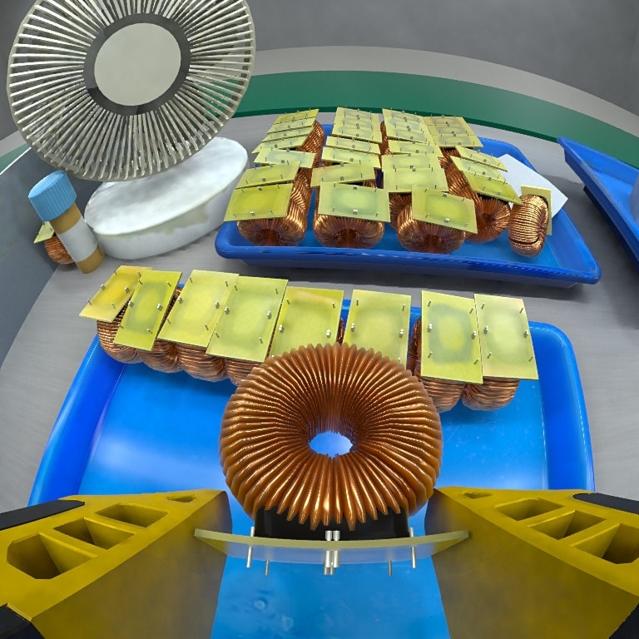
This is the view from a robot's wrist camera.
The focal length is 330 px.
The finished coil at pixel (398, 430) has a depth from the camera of seven centimetres.
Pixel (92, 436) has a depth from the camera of eighteen centimetres.
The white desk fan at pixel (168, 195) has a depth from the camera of twenty-eight centimetres.
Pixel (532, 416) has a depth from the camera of seventeen centimetres.
